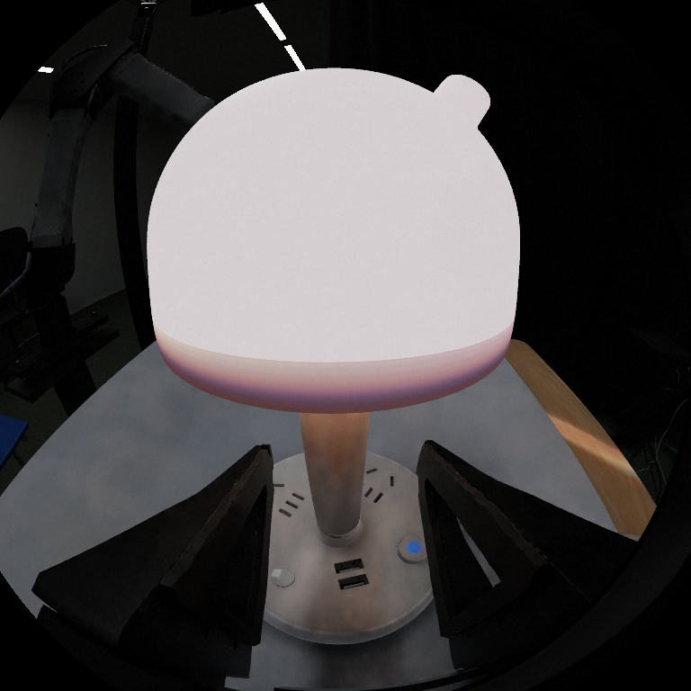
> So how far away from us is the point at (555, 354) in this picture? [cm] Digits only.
105.2
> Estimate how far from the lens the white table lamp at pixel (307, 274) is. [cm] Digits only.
2.8
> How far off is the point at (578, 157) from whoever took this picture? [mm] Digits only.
903
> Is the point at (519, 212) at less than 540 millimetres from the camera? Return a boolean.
false
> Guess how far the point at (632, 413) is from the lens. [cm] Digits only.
85.0
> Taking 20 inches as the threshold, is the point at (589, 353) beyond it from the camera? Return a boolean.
true
